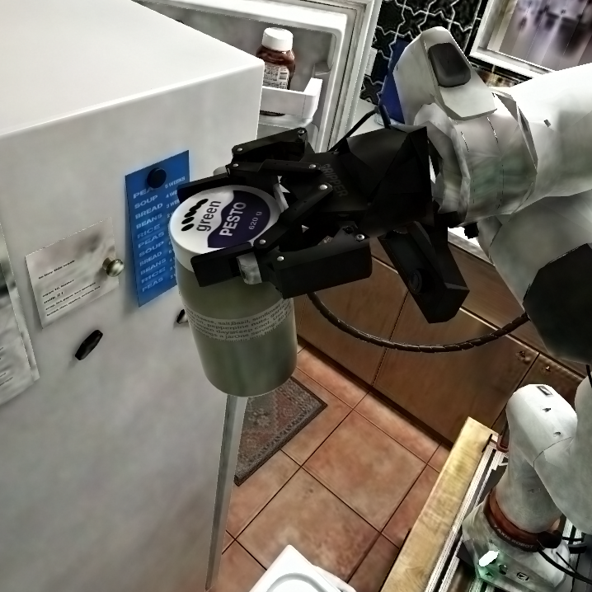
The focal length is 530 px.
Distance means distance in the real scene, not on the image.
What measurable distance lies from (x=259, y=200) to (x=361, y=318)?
179.1cm

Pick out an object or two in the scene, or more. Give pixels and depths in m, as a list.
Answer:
- small note [71, 286]: 0.516 m

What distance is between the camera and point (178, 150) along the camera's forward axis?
20.93 inches

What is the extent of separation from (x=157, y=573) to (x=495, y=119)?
119.1cm

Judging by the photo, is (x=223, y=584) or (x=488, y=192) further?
(x=223, y=584)

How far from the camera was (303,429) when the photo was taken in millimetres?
2157

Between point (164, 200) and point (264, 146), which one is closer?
point (264, 146)

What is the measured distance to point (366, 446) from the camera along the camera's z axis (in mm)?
2143

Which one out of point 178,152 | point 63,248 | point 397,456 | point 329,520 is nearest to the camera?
point 63,248

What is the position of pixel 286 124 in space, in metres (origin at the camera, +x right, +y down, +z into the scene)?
(-0.018, -0.326, 0.989)

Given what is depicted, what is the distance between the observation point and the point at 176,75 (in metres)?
0.497

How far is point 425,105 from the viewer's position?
0.356 metres

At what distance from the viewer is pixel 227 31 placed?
0.969 meters

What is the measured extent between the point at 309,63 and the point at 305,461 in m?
1.498

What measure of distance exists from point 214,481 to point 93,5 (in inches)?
36.64

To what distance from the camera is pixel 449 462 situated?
4.347 ft

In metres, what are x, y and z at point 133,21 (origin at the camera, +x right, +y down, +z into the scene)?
(-0.186, -0.314, 0.587)

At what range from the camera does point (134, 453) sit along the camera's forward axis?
0.815 metres
